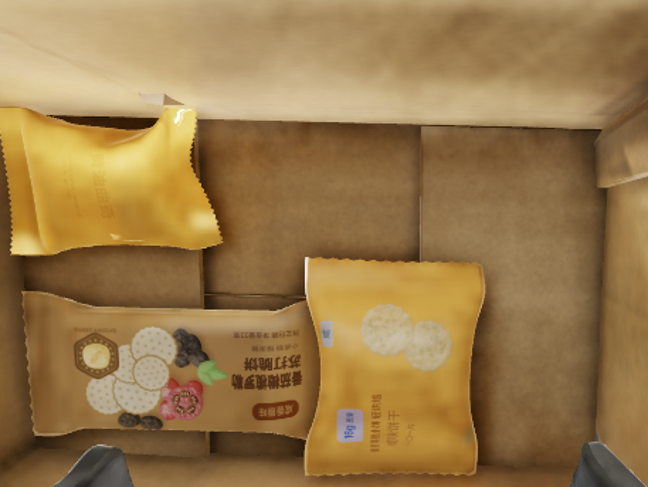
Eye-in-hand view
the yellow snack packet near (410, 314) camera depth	18.9 cm
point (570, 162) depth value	18.7 cm
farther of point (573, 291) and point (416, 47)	point (573, 291)
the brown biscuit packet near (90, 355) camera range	21.6 cm
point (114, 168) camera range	19.4 cm
